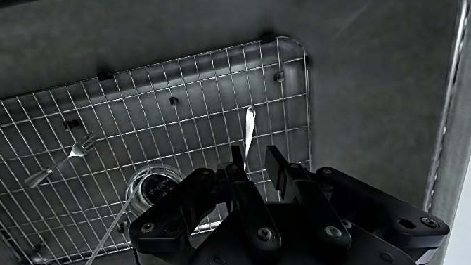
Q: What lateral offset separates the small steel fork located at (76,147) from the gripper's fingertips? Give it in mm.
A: 283mm left.
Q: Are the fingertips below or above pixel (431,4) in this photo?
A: Below.
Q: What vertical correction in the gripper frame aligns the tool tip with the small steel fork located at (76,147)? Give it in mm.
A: 65mm down.
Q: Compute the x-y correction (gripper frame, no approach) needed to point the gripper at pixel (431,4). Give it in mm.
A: 147mm right; 116mm up.
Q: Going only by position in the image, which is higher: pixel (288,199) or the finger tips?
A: The finger tips.
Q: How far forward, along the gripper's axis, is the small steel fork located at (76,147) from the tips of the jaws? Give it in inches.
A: ~6.9in.
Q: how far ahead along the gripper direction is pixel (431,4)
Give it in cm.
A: ~4.0cm.
